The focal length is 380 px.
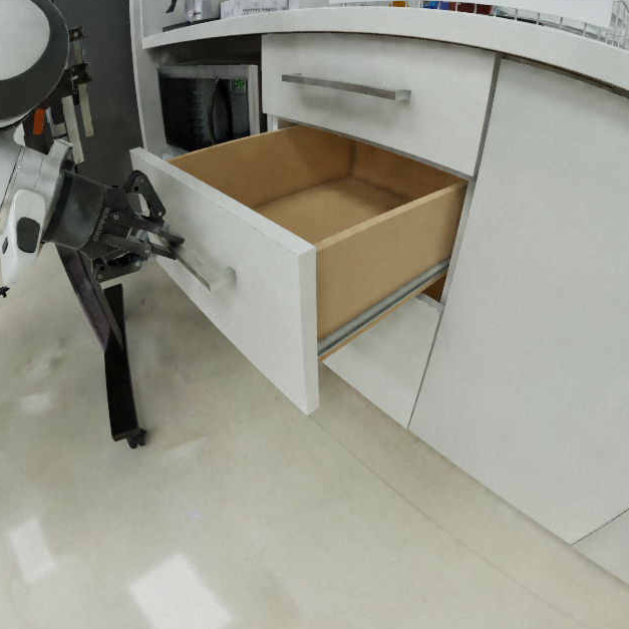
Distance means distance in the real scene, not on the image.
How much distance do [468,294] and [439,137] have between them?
221 millimetres

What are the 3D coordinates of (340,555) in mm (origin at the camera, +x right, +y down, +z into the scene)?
(40, 493, 672)

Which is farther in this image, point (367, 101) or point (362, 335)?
point (362, 335)

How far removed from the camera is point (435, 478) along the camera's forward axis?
2.595ft

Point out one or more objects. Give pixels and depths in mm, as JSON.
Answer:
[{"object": "drawer", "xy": [436, 124], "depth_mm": 414}]

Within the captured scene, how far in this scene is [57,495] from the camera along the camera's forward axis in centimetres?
74.0

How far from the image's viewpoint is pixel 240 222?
1.098 feet

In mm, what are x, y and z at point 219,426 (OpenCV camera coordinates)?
(-245, 281, 914)

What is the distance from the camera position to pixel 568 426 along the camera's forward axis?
1.494 feet

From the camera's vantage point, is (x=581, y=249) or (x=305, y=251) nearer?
(x=305, y=251)

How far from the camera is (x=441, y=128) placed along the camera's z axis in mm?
412

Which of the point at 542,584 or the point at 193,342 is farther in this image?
the point at 193,342

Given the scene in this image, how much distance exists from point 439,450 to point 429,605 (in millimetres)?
336

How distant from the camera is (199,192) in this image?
0.384 metres

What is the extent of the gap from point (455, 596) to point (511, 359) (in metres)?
0.513

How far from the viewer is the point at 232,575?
0.640 metres

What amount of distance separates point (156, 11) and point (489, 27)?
1.121 metres

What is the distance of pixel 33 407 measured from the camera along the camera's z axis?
930 mm
